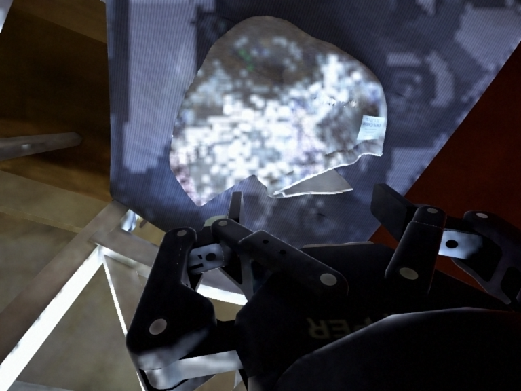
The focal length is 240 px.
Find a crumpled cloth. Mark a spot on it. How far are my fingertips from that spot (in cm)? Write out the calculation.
Where the fingertips would meet: pixel (303, 193), depth ≈ 17.2 cm
Crumpled cloth: pixel (293, 137), depth ≈ 19.3 cm
Forward = object depth - fingertip depth = 19.3 - 17.2 = 2.1 cm
Right of the fingertips ≈ -0.4 cm
Down from the fingertips ≈ -4.5 cm
Distance = sqrt(forward^2 + right^2 + down^2) = sqrt(2.1^2 + (-0.4)^2 + (-4.5)^2) = 5.0 cm
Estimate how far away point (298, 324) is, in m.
0.067
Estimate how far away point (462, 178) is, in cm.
41.3
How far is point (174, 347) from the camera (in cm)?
6.4
